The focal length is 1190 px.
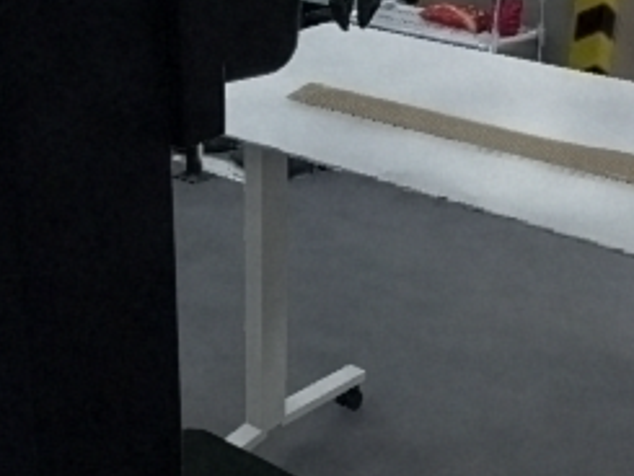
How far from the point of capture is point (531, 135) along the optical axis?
162.9cm

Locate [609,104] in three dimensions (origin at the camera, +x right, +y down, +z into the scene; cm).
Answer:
(43.6, -19.9, 179.0)

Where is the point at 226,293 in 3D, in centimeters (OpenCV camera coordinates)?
(-22.6, 13.9, 295.8)

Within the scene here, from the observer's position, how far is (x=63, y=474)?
42.97 inches

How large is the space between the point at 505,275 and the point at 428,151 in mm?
1542

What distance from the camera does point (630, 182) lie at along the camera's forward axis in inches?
58.86

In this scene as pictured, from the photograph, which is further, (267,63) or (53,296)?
(267,63)

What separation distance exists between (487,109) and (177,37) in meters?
0.818

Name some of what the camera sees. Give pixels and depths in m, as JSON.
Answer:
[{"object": "long tan towel", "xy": [632, 172], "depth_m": 1.512}, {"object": "rack", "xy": [386, 16], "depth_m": 3.634}]

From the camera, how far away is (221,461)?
1.737 m

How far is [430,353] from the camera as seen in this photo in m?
2.707

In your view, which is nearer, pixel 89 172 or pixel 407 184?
pixel 89 172

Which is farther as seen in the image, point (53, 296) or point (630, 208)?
point (630, 208)

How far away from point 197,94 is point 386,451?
1.415 metres

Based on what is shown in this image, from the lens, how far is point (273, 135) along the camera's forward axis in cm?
164.3

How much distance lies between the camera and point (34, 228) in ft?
3.220

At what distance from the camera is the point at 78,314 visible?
1.050 m

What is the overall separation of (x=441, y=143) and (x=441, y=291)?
1.404m
